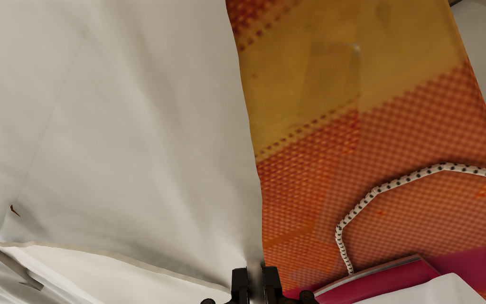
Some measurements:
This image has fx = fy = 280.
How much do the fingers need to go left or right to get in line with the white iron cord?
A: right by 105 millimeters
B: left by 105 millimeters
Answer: A
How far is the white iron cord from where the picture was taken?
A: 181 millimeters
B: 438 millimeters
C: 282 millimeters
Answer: C
